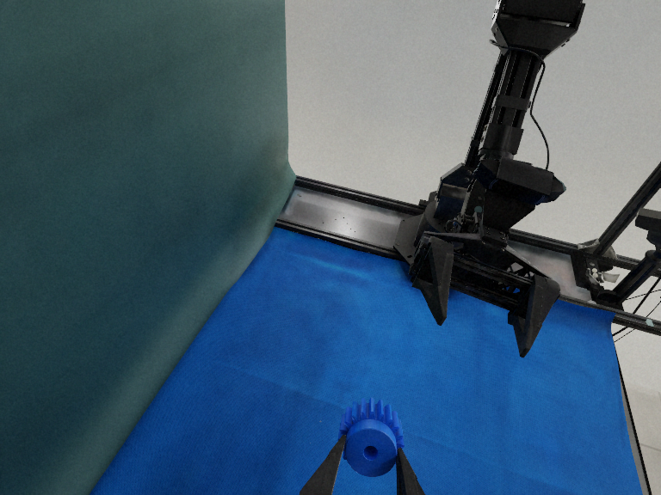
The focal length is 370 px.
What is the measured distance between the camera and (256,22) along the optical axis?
0.596 meters

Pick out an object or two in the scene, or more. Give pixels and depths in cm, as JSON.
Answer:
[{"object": "blue gear", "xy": [377, 438], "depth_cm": 34.8}]

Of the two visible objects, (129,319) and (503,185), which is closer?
(503,185)

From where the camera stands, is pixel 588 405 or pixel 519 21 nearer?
pixel 519 21

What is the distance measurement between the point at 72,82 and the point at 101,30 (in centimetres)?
6.0

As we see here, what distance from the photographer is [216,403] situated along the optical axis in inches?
21.56

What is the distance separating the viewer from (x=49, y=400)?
0.400 m

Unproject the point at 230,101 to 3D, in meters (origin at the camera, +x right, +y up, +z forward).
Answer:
(-0.160, 0.233, 0.584)

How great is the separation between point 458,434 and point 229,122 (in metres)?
0.599

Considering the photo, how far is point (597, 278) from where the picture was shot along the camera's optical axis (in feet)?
2.507

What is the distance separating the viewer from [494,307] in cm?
70.5

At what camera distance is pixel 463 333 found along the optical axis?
2.168ft

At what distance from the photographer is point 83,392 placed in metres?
0.446

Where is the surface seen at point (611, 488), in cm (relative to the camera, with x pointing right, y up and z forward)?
(38.4, -33.0, 49.9)

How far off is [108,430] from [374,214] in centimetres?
65.2

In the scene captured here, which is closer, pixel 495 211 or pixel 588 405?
pixel 495 211

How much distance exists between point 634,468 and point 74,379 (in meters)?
0.754

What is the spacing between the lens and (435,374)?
0.601 metres
